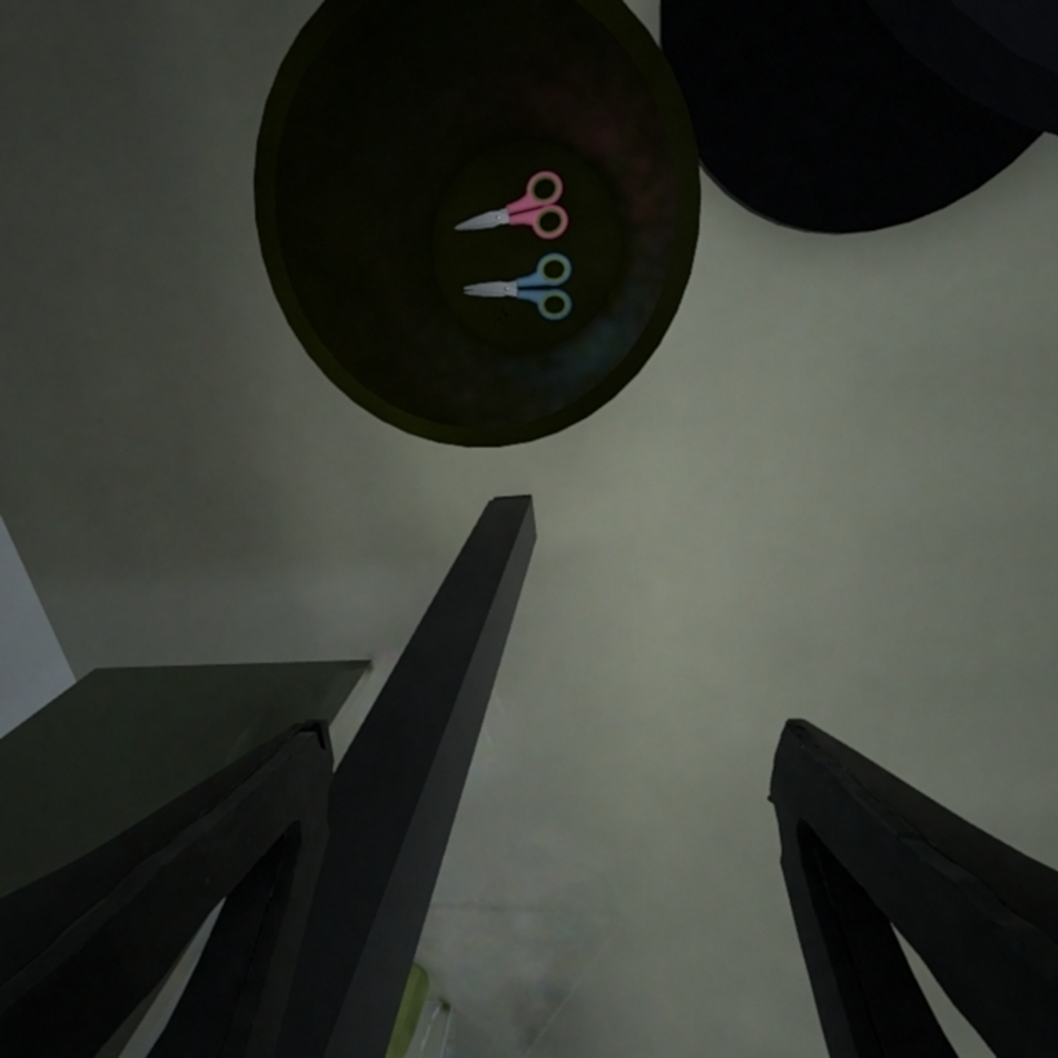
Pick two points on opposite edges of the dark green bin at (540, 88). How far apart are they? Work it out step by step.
Real span ≈ 29.8 cm
Edges: (256, 223), (699, 223)
Apparent span = 699 − 256 = 443 px
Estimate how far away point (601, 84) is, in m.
0.428
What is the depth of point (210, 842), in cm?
6.3
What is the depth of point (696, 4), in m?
0.561
